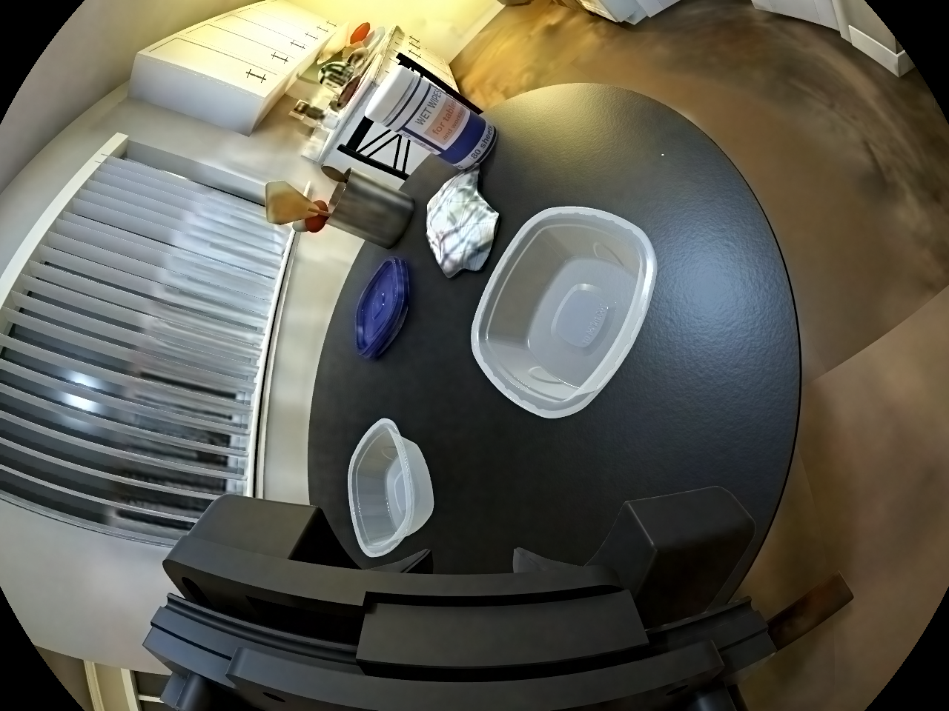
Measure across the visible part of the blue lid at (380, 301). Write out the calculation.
Physical size ≈ 20.6 cm
Edges: (362, 357), (396, 256)
Size in pixels = √((396 - 362)² + (357 - 256)²) = 107 px
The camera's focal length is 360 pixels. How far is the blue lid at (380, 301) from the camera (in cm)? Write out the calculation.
Distance from the camera = focal length · physical size / size in pixels = 360 · 20.6 / 107 = 69.3 cm
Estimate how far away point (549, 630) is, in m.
0.029
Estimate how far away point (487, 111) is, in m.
0.609
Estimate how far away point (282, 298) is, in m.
1.356
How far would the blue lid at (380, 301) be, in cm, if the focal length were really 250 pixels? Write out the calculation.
Distance from the camera = focal length · physical size / size in pixels = 250 · 20.6 / 107 = 48.1 cm
